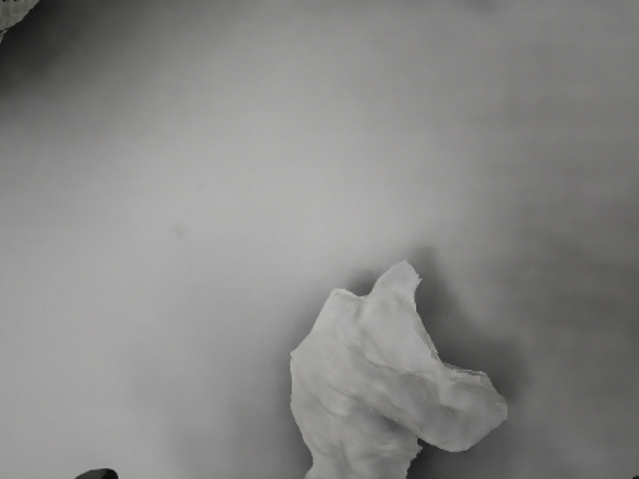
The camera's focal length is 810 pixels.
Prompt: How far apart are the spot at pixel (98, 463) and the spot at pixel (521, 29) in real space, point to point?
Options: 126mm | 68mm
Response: 126mm

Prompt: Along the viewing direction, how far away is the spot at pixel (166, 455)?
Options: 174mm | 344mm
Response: 174mm

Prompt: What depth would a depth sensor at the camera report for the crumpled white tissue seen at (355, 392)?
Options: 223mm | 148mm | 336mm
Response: 148mm

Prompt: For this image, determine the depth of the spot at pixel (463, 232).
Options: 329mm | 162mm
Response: 162mm

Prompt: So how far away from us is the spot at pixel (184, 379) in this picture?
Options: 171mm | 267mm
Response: 171mm

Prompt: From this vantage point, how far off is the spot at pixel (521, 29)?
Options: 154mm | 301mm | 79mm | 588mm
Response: 154mm

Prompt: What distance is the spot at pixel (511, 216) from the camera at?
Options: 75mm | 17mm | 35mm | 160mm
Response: 160mm

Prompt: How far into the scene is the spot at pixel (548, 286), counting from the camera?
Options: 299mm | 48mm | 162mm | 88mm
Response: 162mm

